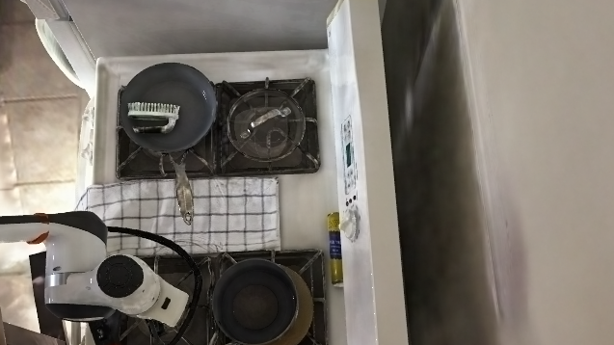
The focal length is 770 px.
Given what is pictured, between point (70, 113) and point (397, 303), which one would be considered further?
point (70, 113)

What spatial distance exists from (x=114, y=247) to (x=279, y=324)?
1.264ft

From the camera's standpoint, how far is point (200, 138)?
1.612 metres

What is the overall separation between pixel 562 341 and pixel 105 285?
683 millimetres

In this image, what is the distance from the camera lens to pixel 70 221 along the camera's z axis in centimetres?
126.8

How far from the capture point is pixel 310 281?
1.615 m

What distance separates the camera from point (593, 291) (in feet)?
2.944

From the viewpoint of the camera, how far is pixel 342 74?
152.2 cm

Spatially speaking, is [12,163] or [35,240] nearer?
[35,240]

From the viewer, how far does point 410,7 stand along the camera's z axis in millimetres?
2049

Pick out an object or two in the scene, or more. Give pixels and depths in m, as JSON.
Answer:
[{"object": "dark saucepan", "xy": [287, 311], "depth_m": 1.533}, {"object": "grate", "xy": [200, 263], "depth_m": 1.565}, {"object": "frying pan", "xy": [193, 89], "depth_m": 1.690}, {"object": "glass pot lid", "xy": [273, 115], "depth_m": 1.622}]

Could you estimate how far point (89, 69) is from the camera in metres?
1.883

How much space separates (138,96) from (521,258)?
908 mm

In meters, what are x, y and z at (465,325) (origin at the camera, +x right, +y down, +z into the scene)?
(0.331, 0.320, 1.607)

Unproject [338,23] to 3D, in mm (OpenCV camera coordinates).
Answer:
(64, -301, 1556)

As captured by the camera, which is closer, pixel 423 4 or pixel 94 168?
pixel 94 168

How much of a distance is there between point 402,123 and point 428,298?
1.818 ft

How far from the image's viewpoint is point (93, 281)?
1.216 m
